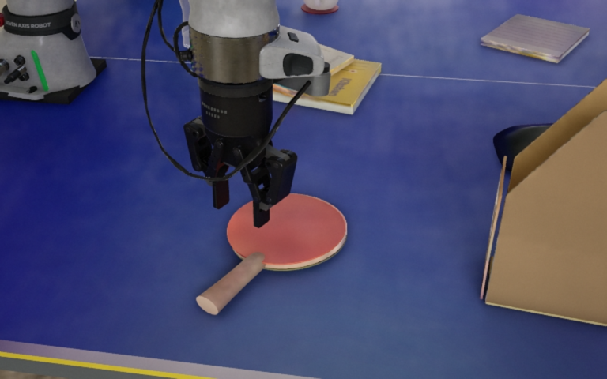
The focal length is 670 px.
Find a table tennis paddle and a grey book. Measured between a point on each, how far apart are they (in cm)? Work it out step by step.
Table tennis paddle: pixel (324, 227), depth ≈ 86.9 cm
Grey book: pixel (552, 38), depth ≈ 141.5 cm
Gap across the image ≈ 61.8 cm
Depth gap = 141.5 - 86.9 = 54.6 cm
Distance = √(gap across the image² + depth gap²) = √(61.8² + 54.6²) = 82.5 cm
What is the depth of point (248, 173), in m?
0.71
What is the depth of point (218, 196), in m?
0.78
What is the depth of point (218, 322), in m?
0.75
